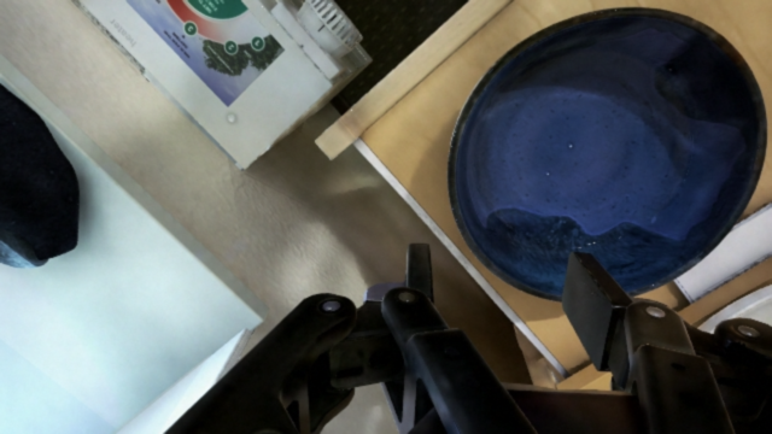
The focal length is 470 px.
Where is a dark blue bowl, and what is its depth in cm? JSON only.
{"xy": [655, 124], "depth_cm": 32.6}
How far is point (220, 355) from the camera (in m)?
0.316
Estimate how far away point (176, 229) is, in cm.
31.0
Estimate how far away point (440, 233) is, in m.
0.378
